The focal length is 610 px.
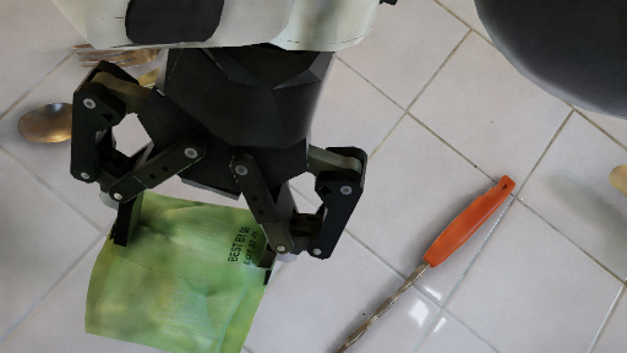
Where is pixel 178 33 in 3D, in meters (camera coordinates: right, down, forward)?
(-0.042, -0.045, 0.191)

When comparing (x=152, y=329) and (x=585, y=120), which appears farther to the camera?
(x=585, y=120)

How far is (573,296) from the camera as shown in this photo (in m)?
0.48

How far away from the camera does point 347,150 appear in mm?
305

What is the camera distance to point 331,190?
29.2 cm

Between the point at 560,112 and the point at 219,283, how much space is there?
34.4 centimetres

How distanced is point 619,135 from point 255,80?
1.355ft

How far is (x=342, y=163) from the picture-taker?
296 millimetres

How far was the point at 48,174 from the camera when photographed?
433 millimetres

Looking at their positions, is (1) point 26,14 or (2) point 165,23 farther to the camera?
(1) point 26,14

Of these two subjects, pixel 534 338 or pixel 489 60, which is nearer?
pixel 534 338

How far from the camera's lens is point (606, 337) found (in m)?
0.47

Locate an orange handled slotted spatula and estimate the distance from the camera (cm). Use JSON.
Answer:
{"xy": [469, 217], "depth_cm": 46.6}

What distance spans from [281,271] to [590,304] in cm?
24.5

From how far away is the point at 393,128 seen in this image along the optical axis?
493 millimetres

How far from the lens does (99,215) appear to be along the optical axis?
16.97 inches

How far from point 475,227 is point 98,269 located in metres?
0.27

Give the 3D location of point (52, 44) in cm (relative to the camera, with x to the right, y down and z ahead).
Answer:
(-19.7, -9.9, 46.1)

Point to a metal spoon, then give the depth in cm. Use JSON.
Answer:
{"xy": [36, 129], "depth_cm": 42.9}
